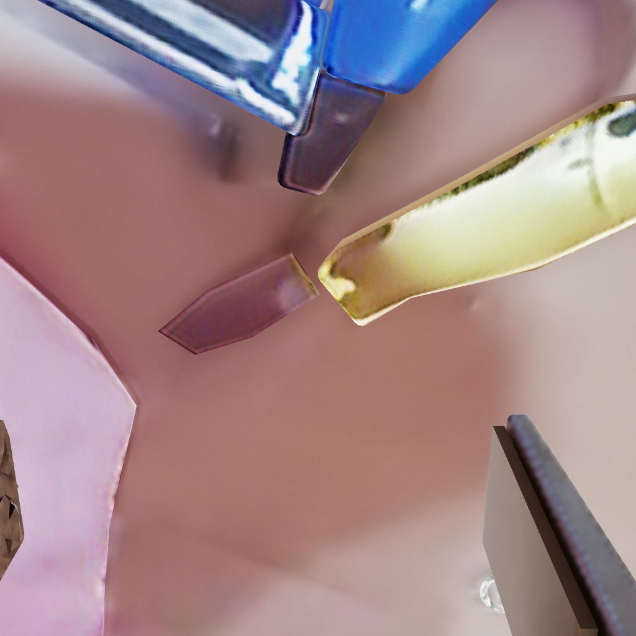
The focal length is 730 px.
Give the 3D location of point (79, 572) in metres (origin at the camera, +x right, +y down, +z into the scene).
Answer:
(-0.118, 0.125, 0.361)

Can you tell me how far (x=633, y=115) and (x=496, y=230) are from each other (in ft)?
0.187

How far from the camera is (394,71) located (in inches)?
9.00

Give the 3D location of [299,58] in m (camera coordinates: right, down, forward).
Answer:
(-0.006, -0.082, 0.231)

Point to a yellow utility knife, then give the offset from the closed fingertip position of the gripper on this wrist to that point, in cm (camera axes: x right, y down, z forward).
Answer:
(390, 261), offset (3.9, -5.0, 13.6)

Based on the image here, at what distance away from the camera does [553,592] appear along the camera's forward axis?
95mm

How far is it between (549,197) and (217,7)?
0.126 metres

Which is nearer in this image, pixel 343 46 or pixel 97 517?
pixel 343 46

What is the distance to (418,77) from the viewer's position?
230mm

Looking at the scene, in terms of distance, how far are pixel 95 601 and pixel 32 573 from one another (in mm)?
34

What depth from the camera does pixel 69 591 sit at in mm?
367

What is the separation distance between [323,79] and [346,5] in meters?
0.025

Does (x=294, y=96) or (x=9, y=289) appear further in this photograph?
(x=9, y=289)

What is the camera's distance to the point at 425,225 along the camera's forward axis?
0.861 feet

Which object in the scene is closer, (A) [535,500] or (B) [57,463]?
(A) [535,500]

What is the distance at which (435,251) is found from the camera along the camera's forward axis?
10.46 inches

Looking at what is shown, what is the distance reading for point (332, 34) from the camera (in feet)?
0.746

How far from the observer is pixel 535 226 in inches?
10.16
